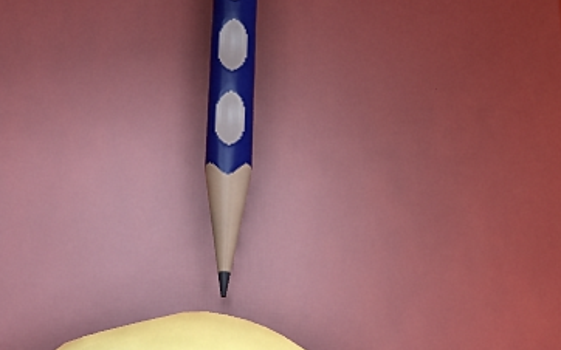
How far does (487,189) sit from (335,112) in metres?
0.029

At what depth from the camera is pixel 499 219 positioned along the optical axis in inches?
9.10

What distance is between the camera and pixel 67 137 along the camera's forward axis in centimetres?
23.5

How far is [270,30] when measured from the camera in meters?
0.244

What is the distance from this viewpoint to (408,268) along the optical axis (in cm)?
22.8

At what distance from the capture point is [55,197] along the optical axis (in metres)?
0.231

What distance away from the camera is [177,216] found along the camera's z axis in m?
0.230

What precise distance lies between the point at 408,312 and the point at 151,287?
4.1cm

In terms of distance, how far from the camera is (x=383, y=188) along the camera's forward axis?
0.233 metres

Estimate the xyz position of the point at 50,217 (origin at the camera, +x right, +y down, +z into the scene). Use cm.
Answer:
(-3.8, 0.7, 22.9)

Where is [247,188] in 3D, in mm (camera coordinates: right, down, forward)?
(-5, 2, 227)

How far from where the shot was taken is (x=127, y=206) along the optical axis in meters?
0.230

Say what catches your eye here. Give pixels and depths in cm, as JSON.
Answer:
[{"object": "blue pencil", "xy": [228, 118], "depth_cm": 23.0}]
